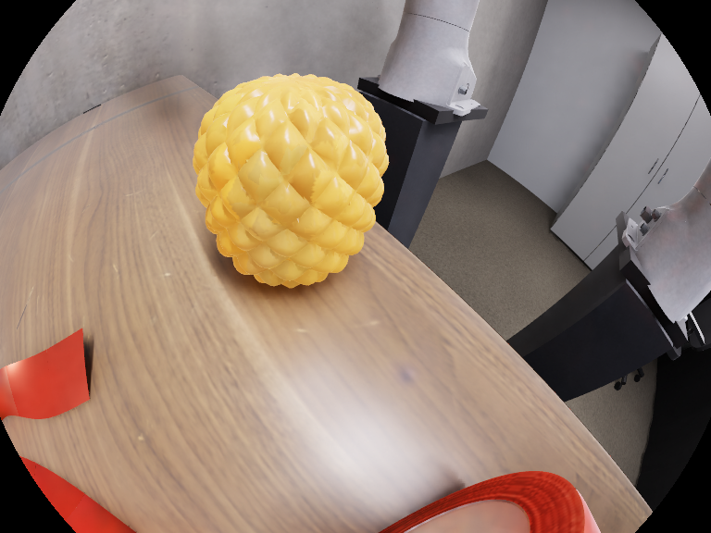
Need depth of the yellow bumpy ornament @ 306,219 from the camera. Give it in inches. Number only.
3.4
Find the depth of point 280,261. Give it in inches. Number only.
4.0
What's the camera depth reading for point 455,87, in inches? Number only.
12.6
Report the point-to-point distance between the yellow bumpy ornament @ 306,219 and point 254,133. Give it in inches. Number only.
1.3
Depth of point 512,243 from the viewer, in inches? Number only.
62.5
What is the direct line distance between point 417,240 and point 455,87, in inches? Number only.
45.0
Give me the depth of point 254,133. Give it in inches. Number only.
2.7
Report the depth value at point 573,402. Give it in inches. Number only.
36.9
